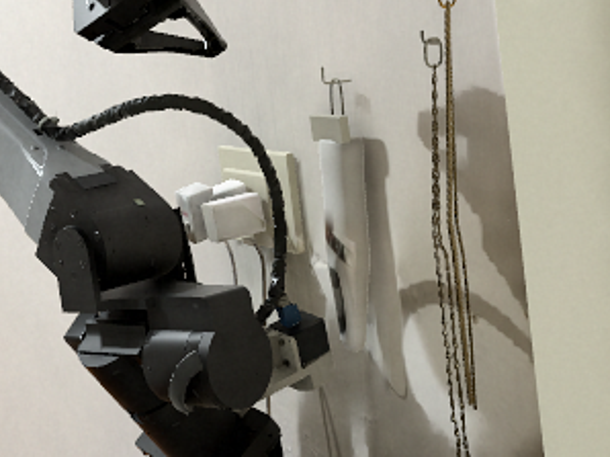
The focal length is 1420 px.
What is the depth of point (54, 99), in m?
1.516
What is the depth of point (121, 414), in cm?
146.7
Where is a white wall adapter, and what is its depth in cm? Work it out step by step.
Position in the image: (246, 208)
Endpoints: (204, 224), (261, 210)
Apparent span = √((261 - 204)² + (224 - 210)²) = 59 px
True span ≈ 4.5 cm
Distance = focal length × true span / apparent span = 1420 × 4.5 / 59 = 108.3 cm
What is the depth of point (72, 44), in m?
1.443
